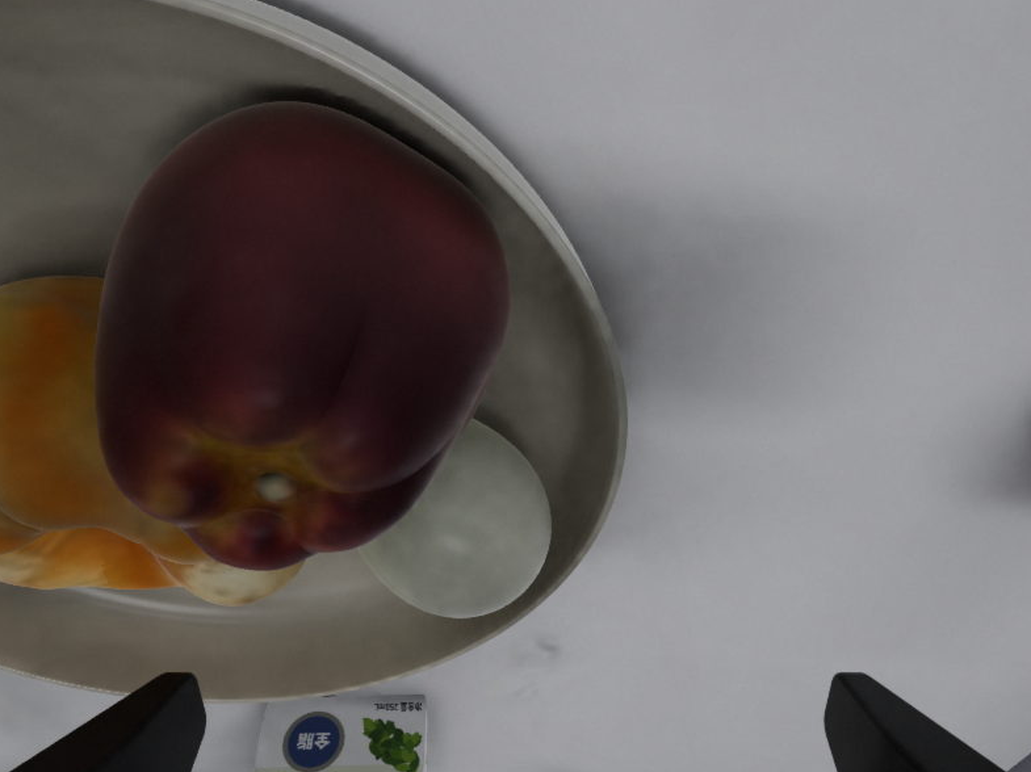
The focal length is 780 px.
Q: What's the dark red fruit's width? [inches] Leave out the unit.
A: 2.5
